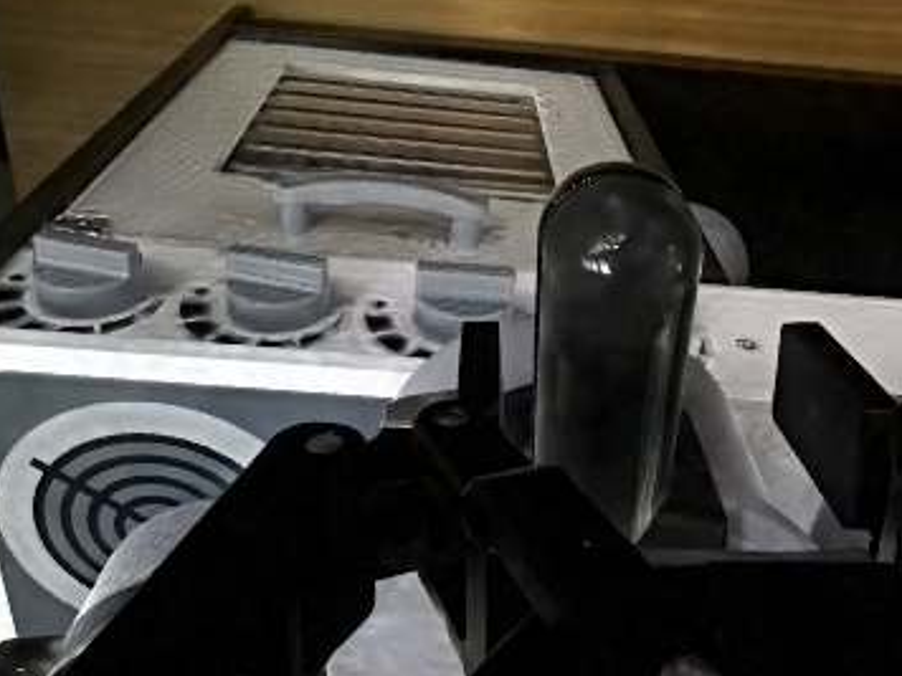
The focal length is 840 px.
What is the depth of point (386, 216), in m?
0.41
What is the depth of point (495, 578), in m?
0.10
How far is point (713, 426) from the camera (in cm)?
22.2
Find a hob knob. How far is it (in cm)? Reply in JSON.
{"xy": [59, 262], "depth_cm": 31.5}
